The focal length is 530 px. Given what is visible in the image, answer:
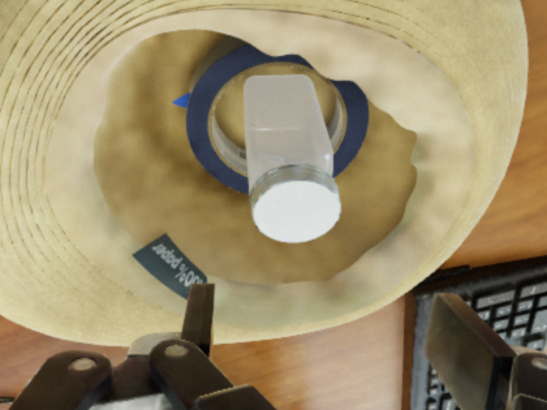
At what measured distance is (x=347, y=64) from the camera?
0.234m

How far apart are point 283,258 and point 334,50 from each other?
0.155 m

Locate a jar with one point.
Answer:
(291,107)

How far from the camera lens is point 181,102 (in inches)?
12.12

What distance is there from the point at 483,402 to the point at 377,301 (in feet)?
0.633

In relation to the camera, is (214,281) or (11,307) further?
(214,281)

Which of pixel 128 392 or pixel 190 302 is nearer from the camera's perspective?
pixel 128 392

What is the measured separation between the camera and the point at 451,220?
30.8 cm

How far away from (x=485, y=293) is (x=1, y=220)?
1.241ft

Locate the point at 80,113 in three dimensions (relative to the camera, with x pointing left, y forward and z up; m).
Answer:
(0.083, 0.224, 0.039)

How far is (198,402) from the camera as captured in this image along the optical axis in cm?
9.1

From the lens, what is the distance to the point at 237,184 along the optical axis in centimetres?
34.1

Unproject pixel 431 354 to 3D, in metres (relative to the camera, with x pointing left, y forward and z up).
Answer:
(-0.047, 0.162, -0.044)

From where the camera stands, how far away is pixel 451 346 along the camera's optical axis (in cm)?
14.8

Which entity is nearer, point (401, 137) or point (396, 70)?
point (396, 70)

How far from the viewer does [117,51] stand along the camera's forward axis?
213 mm

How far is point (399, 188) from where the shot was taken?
341mm

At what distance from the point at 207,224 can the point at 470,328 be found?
22.7cm
